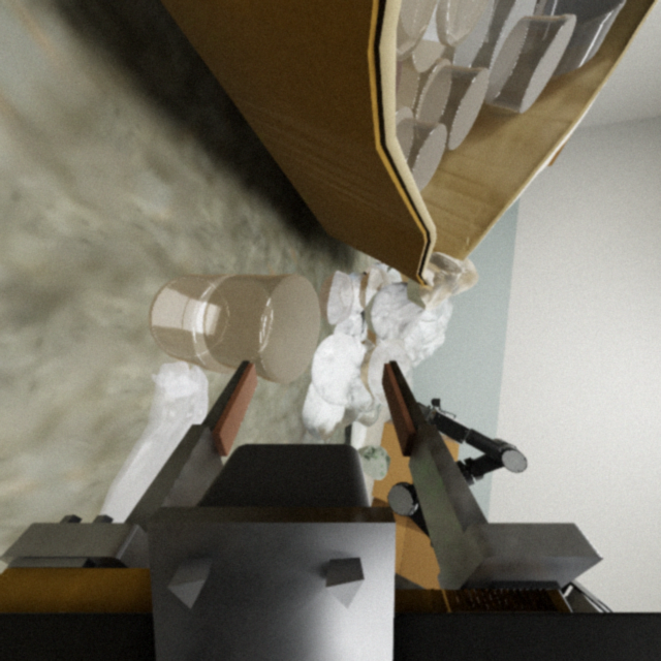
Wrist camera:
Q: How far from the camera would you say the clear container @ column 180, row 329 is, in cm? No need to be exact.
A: Approximately 18 centimeters
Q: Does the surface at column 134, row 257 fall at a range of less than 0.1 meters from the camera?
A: No
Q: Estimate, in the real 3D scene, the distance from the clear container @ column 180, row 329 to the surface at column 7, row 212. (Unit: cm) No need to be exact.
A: Approximately 11 centimeters
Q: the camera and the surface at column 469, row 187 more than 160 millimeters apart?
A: Yes
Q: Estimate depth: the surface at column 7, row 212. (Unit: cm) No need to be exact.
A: Approximately 13 centimeters
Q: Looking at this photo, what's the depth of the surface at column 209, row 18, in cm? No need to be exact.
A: Approximately 14 centimeters
